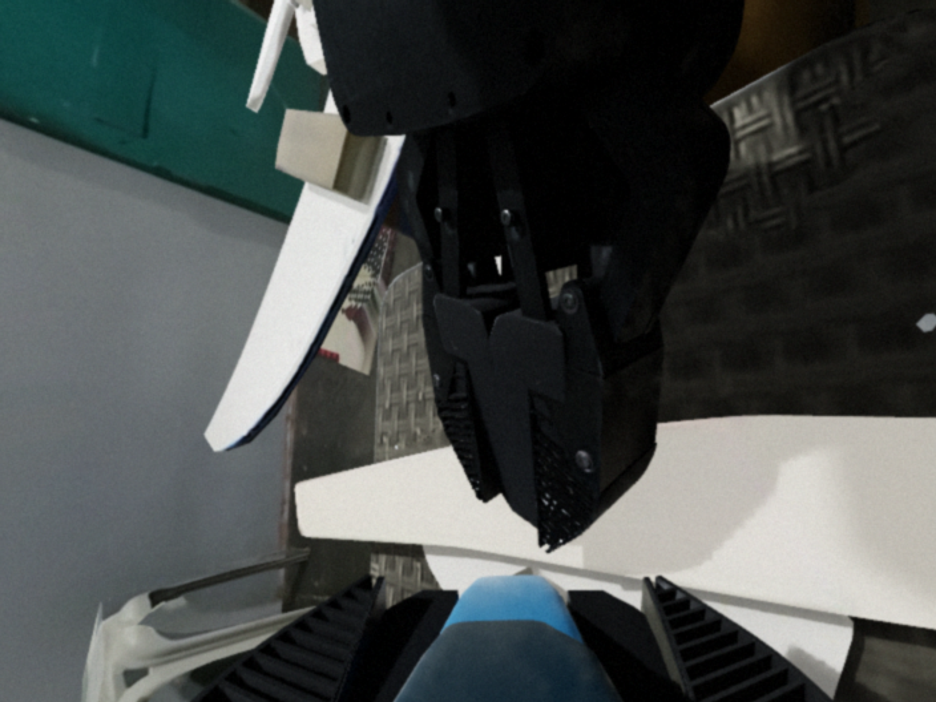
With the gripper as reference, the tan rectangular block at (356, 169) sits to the left.
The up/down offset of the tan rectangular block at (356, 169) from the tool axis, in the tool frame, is 174 millimeters up.
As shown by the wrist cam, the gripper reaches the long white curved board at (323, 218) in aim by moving up.
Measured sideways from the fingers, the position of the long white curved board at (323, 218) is 178 millimeters to the left.
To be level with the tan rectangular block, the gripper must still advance 249 millimeters.
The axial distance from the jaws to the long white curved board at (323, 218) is 326 millimeters.
